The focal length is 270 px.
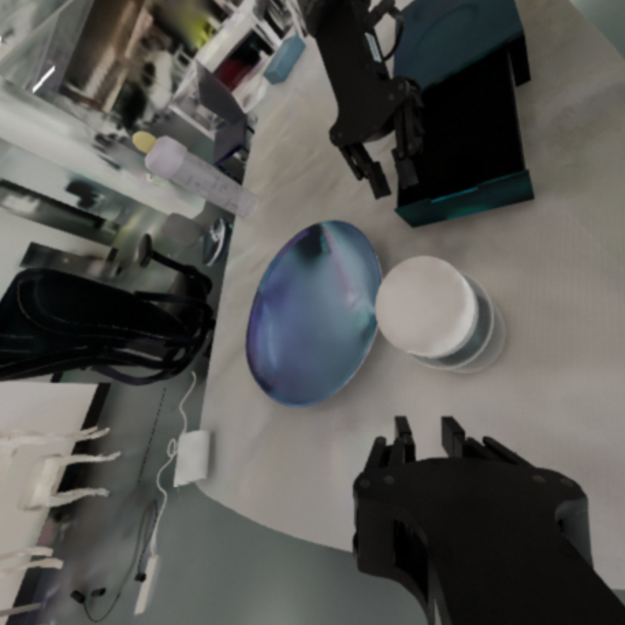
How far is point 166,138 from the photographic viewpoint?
1.633 ft

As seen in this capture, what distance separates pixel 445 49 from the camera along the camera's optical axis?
0.252 meters

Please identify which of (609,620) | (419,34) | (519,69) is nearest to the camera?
(609,620)

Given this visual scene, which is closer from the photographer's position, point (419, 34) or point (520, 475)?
point (520, 475)

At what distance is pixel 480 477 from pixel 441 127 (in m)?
0.369

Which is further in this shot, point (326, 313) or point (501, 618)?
point (326, 313)

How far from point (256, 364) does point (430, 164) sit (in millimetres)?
363

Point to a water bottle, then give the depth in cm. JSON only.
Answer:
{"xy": [233, 192], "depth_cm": 58.3}

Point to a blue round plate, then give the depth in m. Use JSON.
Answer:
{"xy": [307, 343], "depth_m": 0.390}

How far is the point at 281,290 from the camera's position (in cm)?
46.4

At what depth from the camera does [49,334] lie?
3.977 feet

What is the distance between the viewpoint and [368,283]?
33.0cm

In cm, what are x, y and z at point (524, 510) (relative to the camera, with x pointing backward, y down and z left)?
(-9.3, 6.6, -7.5)

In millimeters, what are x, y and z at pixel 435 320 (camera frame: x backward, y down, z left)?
(-163, 2, -81)

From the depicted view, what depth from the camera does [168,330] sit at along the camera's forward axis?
1.472 m

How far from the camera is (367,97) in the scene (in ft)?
0.607

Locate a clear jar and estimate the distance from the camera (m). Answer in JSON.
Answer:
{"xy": [486, 338], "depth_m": 0.174}

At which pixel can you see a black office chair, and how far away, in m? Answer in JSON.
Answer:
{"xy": [97, 326], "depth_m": 1.282}

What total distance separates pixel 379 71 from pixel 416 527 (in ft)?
0.900

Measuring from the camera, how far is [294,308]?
0.430m

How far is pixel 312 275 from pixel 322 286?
0.032 meters
